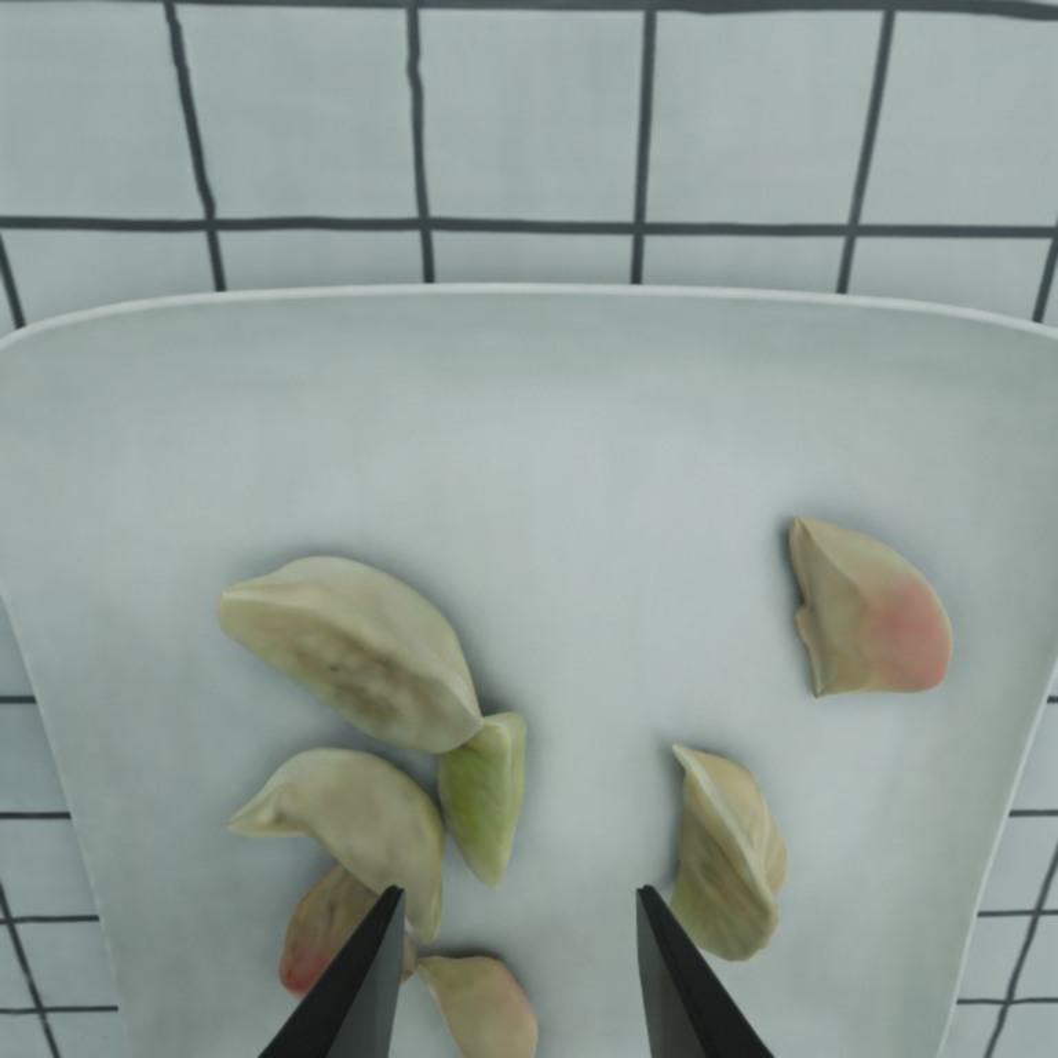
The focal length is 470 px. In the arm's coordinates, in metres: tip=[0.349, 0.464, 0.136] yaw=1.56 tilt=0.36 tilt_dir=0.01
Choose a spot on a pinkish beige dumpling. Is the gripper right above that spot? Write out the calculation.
Pinkish beige dumpling: pixel (845, 631)
Spot straight below the gripper: (522, 734)
Gap right in the image ≈ 0.072 m
Gap up in the image ≈ 0.032 m
Image right, in the arm's axes = (cos(yaw), sin(yaw)) = (cos(1.56), sin(1.56)) = (0.011, 1.000)
Image up, in the arm's axes = (-sin(yaw), cos(yaw)) = (-1.000, 0.011)
Move = gap right × image right + gap up × image up = 0.072 × (0.011, 1.000) + 0.032 × (-1.000, 0.011) = (-0.031, 0.072) m
Goal = tip + move = (0.349, 0.464) + (-0.031, 0.072) = (0.318, 0.536) m
Distance to move = √((-0.031)² + 0.072²) = 0.078 m
Lined up (within 0.02 m)? 0.078 ≥ 0.02, so no
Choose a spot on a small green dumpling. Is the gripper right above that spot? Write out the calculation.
Small green dumpling: pixel (469, 780)
Spot straight below the gripper: (522, 734)
Gap right in the image ≈ -0.013 m
Gap up in the image ≈ -0.008 m
Image right, in the arm's axes = (cos(yaw), sin(yaw)) = (cos(1.56), sin(1.56)) = (0.011, 1.000)
Image up, in the arm's axes = (-sin(yaw), cos(yaw)) = (-1.000, 0.011)
Move = gap right × image right + gap up × image up = -0.013 × (0.011, 1.000) + (-0.008) × (-1.000, 0.011) = (0.008, -0.013) m
Goal = tip + move = (0.349, 0.464) + (0.008, -0.013) = (0.357, 0.451) m
Distance to move = √(0.008² + (-0.013)²) = 0.015 m
Lined up (within 0.02 m)? 0.015 < 0.02, so yes
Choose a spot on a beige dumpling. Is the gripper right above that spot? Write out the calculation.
Beige dumpling: pixel (289, 610)
Spot straight below the gripper: (522, 734)
Gap right in the image ≈ -0.044 m
Gap up in the image ≈ 0.042 m
Image right, in the arm's axes = (cos(yaw), sin(yaw)) = (cos(1.56), sin(1.56)) = (0.011, 1.000)
Image up, in the arm's axes = (-sin(yaw), cos(yaw)) = (-1.000, 0.011)
Move = gap right × image right + gap up × image up = -0.044 × (0.011, 1.000) + 0.042 × (-1.000, 0.011) = (-0.042, -0.044) m
Goal = tip + move = (0.349, 0.464) + (-0.042, -0.044) = (0.307, 0.420) m
Distance to move = √((-0.042)² + (-0.044)²) = 0.061 m
Lined up (within 0.02 m)? 0.061 ≥ 0.02, so no
